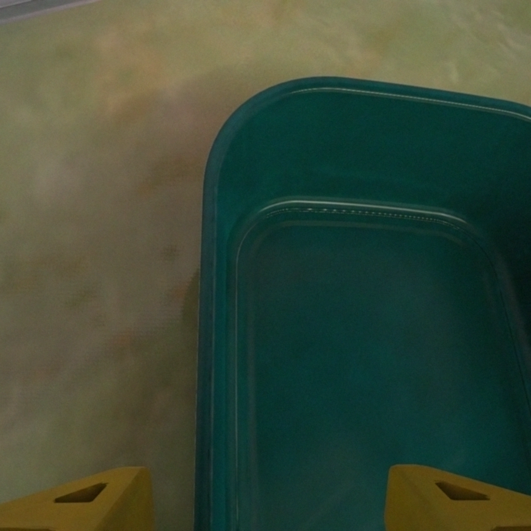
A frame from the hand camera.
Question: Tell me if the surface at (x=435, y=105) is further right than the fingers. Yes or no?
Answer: Yes.

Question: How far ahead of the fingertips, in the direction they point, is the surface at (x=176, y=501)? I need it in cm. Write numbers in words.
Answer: Six centimetres.

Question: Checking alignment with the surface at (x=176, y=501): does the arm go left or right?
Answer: Left.

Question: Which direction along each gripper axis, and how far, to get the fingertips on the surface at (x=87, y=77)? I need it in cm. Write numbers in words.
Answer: Left by nine centimetres, then up by eight centimetres, then forward by eighteen centimetres.

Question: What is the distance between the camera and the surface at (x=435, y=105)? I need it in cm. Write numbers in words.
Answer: Seventeen centimetres.

